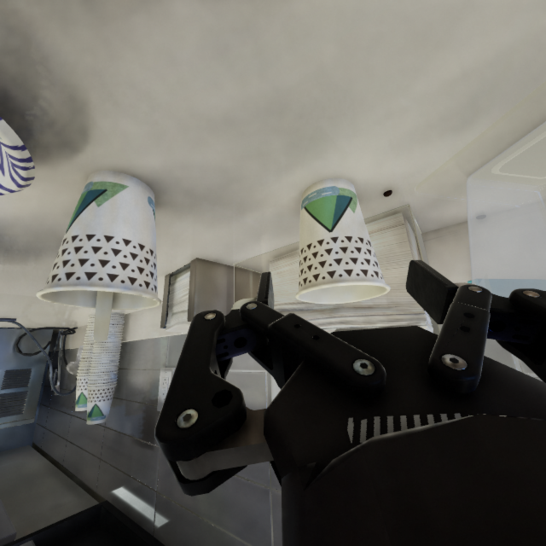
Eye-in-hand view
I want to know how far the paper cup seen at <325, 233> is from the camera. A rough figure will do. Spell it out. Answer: nine inches
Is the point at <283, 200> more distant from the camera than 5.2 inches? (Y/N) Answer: Y
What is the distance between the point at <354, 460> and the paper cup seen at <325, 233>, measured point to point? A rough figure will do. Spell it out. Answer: eight inches
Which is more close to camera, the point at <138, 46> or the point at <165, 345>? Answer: the point at <138, 46>
